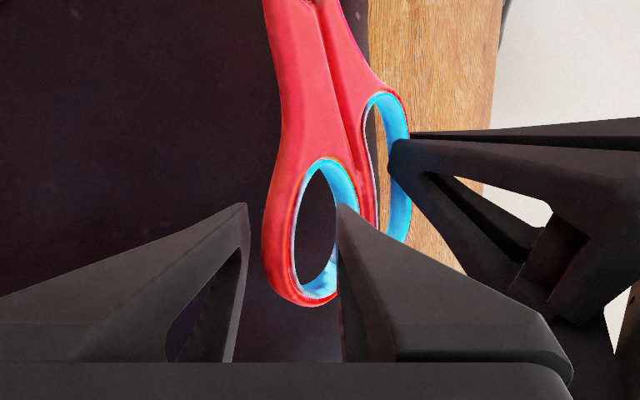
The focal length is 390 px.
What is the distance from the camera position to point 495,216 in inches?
5.93

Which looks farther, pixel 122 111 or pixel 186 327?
pixel 186 327

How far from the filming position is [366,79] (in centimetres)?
12.2

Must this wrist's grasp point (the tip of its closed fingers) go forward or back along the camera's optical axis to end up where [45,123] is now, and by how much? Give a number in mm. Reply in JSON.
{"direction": "back", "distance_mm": 18}

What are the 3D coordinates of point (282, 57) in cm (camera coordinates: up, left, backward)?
(3.7, 1.0, -10.2)

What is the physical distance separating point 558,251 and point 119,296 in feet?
0.379

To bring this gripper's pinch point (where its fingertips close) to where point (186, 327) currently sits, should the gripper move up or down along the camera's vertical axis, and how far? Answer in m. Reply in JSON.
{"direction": "down", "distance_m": 0.041}

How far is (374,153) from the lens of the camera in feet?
0.716

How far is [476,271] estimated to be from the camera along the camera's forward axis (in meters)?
0.136

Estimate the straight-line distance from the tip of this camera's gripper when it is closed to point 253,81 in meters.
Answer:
0.061

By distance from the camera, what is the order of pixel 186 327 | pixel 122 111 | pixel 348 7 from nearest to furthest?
pixel 122 111 → pixel 186 327 → pixel 348 7

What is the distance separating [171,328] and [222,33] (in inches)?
4.18

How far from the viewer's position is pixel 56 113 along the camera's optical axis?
0.346 ft

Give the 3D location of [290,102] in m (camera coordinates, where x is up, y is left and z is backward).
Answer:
(0.026, 0.008, -0.107)

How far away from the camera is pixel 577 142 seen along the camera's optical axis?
0.387 ft

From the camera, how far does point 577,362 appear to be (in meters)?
0.106

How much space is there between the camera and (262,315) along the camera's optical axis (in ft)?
0.566

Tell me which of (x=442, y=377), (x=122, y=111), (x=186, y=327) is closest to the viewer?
(x=442, y=377)

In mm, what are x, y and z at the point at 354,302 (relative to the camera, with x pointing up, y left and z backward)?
(-27, -9, -102)

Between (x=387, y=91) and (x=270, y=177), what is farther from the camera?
(x=270, y=177)

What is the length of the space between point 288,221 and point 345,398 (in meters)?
0.072

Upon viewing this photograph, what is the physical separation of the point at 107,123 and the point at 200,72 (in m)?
0.035

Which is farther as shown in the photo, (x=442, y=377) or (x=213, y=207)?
(x=213, y=207)

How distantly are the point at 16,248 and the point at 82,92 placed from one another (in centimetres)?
4.6

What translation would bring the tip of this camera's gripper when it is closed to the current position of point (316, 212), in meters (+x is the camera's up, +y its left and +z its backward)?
(0.000, -0.007, -0.068)

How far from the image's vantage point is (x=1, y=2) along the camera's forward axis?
3.64 inches

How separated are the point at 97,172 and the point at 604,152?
0.142m
